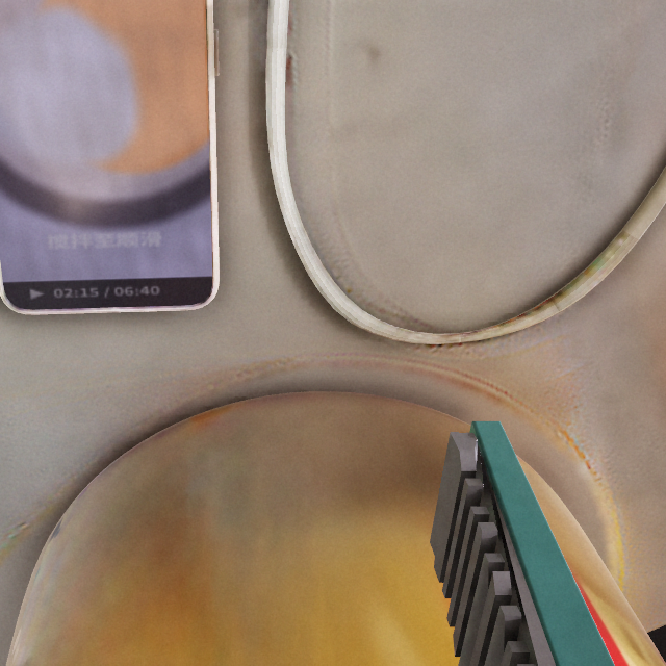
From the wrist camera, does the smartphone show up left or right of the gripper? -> left
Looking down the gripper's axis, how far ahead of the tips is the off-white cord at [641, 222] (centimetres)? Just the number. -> 18.7
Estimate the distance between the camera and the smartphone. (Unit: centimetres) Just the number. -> 31.4
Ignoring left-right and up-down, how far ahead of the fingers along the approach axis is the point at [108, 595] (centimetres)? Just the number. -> 8.5
